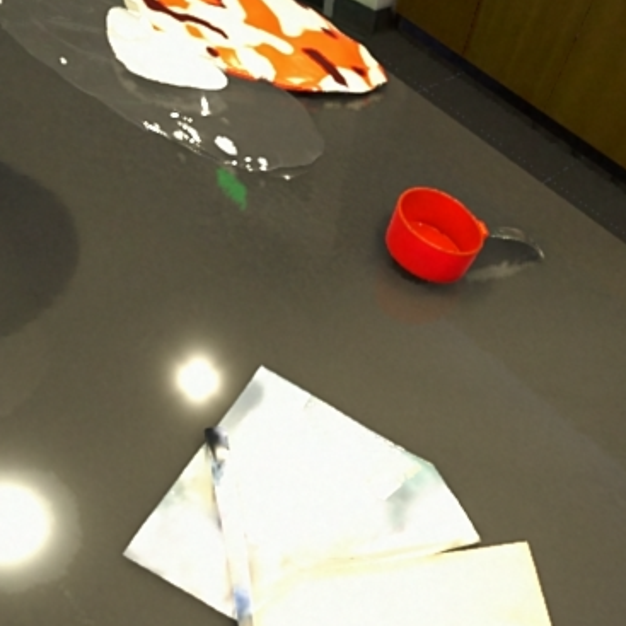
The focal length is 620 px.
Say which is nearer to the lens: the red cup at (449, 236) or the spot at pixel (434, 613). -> The spot at pixel (434, 613).
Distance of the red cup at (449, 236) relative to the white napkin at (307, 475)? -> 261 millimetres.
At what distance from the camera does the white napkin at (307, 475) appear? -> 381 millimetres.
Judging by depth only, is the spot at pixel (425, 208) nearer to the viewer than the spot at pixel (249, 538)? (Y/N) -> N.
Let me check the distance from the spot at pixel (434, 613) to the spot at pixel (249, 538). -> 116 millimetres.
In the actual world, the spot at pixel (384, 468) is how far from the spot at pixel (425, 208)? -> 239 millimetres.
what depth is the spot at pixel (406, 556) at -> 347 millimetres.
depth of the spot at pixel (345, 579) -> 341 millimetres.
